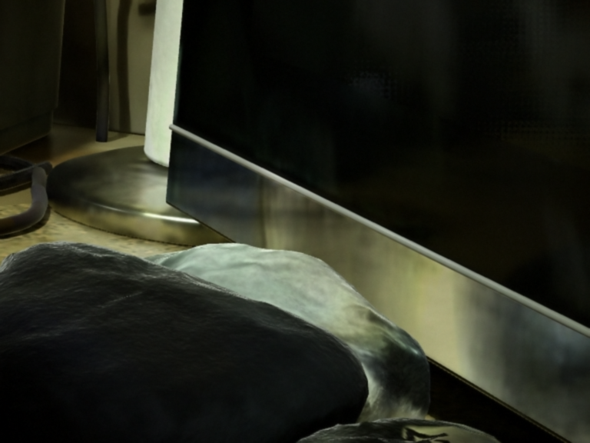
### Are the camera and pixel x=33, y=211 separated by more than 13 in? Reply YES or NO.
YES

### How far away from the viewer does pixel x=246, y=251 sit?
About 19.6 in

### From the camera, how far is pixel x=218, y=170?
About 25.9 in

